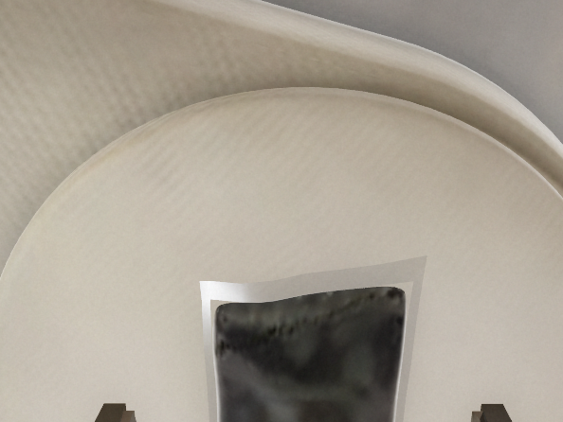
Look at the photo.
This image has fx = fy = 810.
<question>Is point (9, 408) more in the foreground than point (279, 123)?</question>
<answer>No</answer>
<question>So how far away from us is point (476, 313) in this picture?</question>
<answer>About 172 mm</answer>
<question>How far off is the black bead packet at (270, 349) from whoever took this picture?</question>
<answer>About 161 mm</answer>
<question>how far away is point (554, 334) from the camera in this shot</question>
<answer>About 174 mm</answer>
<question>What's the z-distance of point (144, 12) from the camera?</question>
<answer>About 157 mm</answer>
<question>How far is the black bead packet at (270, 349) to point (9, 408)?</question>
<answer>About 67 mm</answer>
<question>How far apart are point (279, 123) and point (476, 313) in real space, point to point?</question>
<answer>About 60 mm</answer>
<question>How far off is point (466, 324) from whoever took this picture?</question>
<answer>About 174 mm</answer>
